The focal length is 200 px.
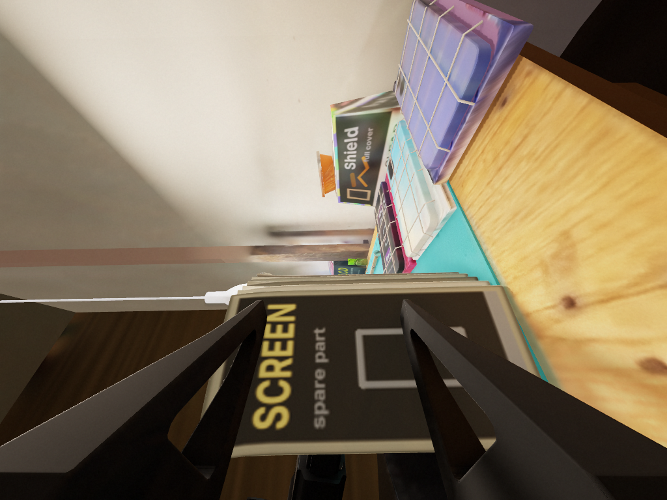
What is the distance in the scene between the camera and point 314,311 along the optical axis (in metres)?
0.112

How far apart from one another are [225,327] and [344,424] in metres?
0.069

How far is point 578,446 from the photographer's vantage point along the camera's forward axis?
0.034 metres

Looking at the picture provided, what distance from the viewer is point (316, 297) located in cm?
11.5

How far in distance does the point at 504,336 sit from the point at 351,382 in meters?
0.085

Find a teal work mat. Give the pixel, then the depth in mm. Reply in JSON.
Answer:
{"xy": [459, 246], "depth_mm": 157}

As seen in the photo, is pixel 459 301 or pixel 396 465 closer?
pixel 459 301

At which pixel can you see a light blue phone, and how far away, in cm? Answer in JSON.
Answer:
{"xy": [418, 230], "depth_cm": 20.2}

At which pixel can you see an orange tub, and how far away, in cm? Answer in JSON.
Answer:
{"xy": [329, 176], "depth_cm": 38.0}

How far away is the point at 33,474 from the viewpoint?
0.031 meters

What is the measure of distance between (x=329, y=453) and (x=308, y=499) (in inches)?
15.93

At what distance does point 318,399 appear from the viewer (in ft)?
0.307

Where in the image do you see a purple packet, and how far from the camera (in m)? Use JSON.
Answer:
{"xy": [502, 41], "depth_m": 0.103}

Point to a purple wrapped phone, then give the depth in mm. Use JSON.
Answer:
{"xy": [451, 83], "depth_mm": 135}

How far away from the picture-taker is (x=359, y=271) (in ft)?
2.089

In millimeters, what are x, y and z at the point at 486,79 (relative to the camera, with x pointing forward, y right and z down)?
(114, 89, -99)

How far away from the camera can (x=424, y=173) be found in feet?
0.669

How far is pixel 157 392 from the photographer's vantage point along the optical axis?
0.151 ft

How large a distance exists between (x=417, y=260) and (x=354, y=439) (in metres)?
0.188

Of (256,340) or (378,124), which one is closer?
(256,340)

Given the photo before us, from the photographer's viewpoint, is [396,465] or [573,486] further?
[396,465]

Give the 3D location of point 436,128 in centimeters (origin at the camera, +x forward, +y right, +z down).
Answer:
(15.4, 8.1, -9.6)
